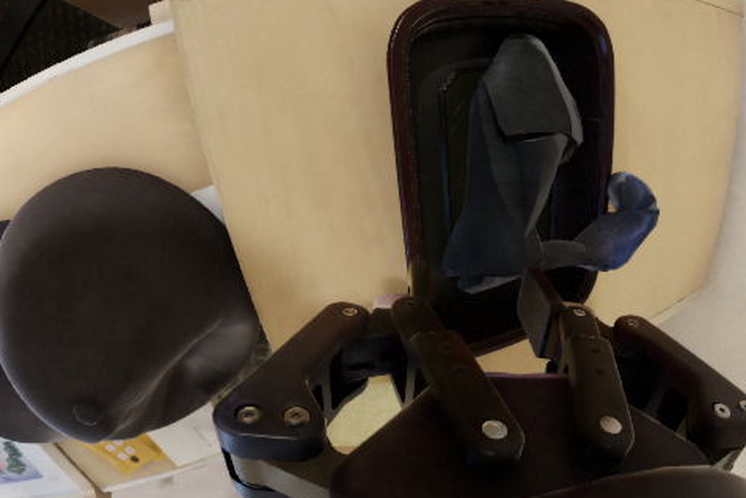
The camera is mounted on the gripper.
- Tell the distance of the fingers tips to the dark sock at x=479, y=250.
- It's 0.075m.
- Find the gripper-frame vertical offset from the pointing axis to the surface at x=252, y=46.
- Should be 0.104m up.
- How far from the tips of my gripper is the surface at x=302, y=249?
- Around 0.111m to the surface at x=302, y=249.
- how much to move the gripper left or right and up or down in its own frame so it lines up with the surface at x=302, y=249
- It's 0.088m left and 0.011m down in the gripper's frame.
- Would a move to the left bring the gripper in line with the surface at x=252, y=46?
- yes
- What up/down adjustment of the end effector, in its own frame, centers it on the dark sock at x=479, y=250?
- Shift 0.012m down.
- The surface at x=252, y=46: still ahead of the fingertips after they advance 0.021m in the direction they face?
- yes
